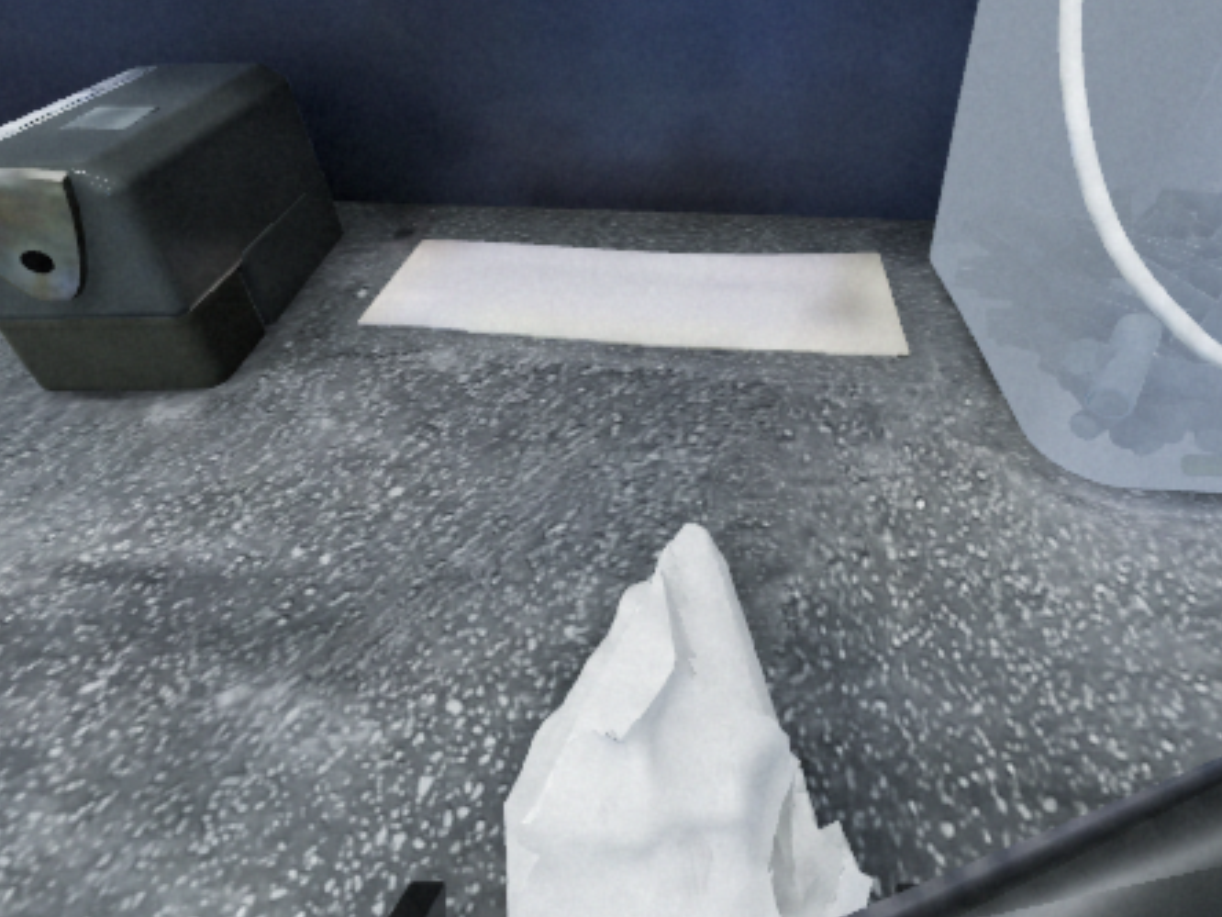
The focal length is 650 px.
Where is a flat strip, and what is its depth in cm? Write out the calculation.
Pixel: (672, 312)
Edges: (385, 286), (894, 305)
Size in pixels = √((894 - 385)² + (305 - 286)²) = 509 px
Actual size ≈ 26.9 cm
Distance = focal length × actual size / size in pixels = 650 × 26.9 / 509 = 34.4 cm
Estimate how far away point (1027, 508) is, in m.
0.23
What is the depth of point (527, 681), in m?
0.19
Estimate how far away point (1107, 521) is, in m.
0.23
